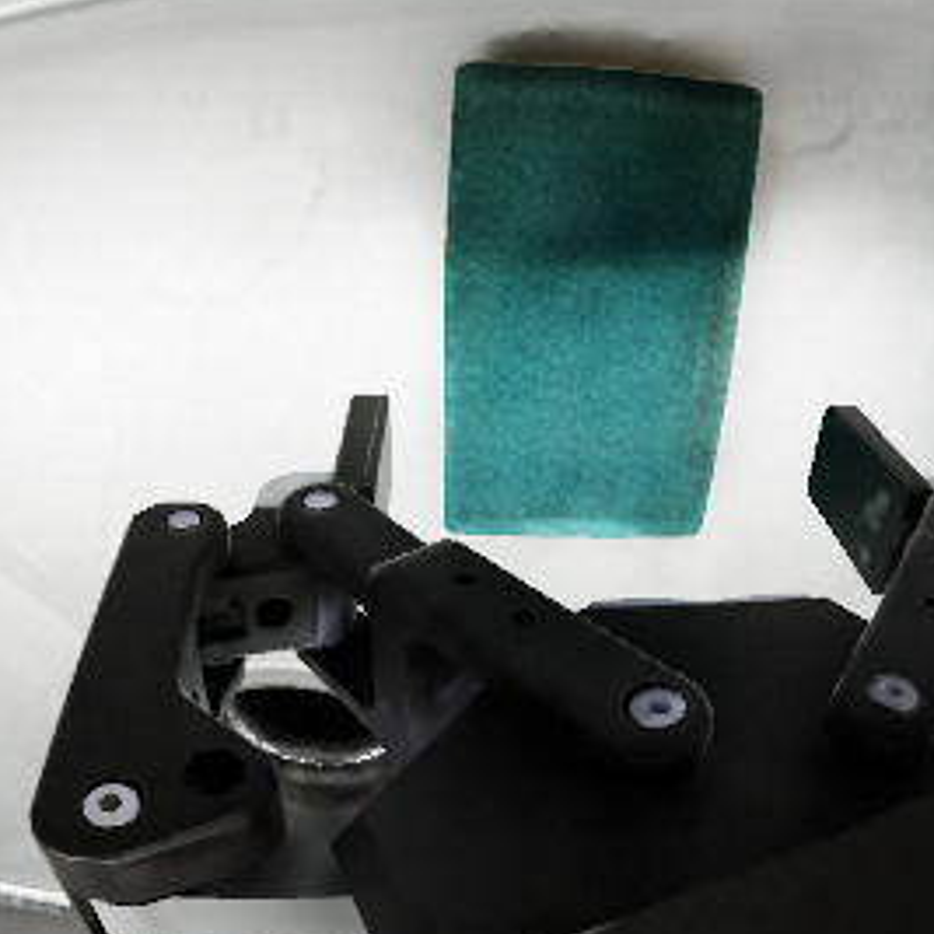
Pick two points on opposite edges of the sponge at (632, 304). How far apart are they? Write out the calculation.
Actual span ≈ 7.1 cm
Endpoints: (444, 294), (740, 311)
Span in pixels = √((740 - 444)² + (311 - 294)²) = 296 px
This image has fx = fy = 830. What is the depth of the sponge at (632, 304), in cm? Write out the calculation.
Depth = focal length × actual span / span in pixels = 830 × 7.1 / 296 = 19.9 cm
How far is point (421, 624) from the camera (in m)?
0.09
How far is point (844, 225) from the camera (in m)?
0.20
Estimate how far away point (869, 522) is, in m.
0.13
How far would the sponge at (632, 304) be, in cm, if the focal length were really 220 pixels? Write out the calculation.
Depth = focal length × actual span / span in pixels = 220 × 7.1 / 296 = 5.3 cm
